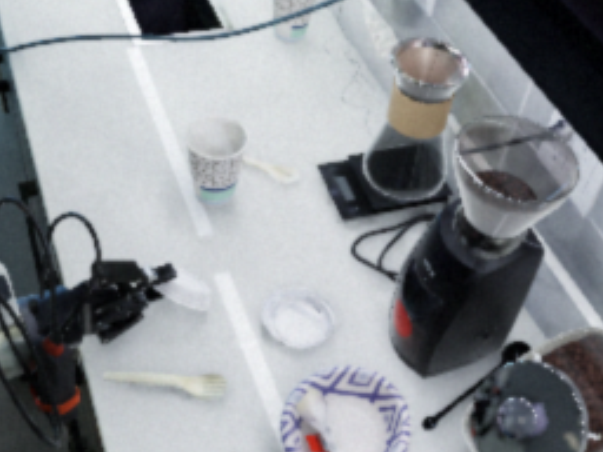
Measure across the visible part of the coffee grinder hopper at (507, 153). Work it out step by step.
True span ≈ 13.7 cm
Opposite edges: (459, 129), (574, 187)
Span in pixels = √((574 - 459)² + (187 - 129)²) = 129 px
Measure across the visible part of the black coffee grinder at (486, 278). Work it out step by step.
True span ≈ 15.3 cm
Opposite edges: (414, 247), (527, 296)
Span in pixels = √((527 - 414)² + (296 - 247)²) = 123 px
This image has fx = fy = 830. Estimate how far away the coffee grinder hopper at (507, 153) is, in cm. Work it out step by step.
Depth = focal length · true span / span in pixels = 830 · 13.7 / 129 = 88.1 cm
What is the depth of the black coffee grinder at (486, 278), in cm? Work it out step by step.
Depth = focal length · true span / span in pixels = 830 · 15.3 / 123 = 103.2 cm
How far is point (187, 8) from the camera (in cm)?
180.3
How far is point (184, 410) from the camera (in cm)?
98.9
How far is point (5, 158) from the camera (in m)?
2.364
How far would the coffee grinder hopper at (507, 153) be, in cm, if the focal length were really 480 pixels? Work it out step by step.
Depth = focal length · true span / span in pixels = 480 · 13.7 / 129 = 51.0 cm
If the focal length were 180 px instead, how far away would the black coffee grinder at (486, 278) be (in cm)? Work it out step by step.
Depth = focal length · true span / span in pixels = 180 · 15.3 / 123 = 22.4 cm
